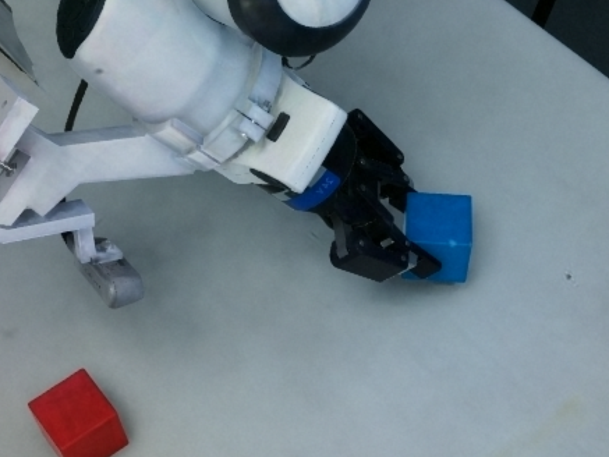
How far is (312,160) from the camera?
0.99 meters

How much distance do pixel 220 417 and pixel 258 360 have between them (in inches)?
2.21

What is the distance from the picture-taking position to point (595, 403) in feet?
3.63

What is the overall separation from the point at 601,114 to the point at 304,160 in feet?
1.25

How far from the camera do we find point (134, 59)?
956mm

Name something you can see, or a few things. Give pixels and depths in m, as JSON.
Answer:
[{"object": "blue cube", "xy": [441, 220], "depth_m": 1.139}, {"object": "red cube", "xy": [70, 413], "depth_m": 1.084}]

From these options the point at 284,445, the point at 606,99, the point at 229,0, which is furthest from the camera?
the point at 606,99

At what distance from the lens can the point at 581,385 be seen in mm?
1117

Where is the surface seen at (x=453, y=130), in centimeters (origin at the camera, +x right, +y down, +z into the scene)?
(12.7, -8.4, 126.8)

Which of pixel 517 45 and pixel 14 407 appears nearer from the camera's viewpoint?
pixel 14 407

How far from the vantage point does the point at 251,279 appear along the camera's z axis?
1.20m

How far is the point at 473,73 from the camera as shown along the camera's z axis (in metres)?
1.30

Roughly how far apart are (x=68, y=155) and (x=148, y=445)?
0.25m

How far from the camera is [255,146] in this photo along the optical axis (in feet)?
3.30

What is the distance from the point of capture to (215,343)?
1166 mm

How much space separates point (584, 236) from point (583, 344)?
101 mm

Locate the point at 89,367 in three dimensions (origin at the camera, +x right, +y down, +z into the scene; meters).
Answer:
(-0.168, 0.109, 1.164)

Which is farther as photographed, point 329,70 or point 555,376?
point 329,70
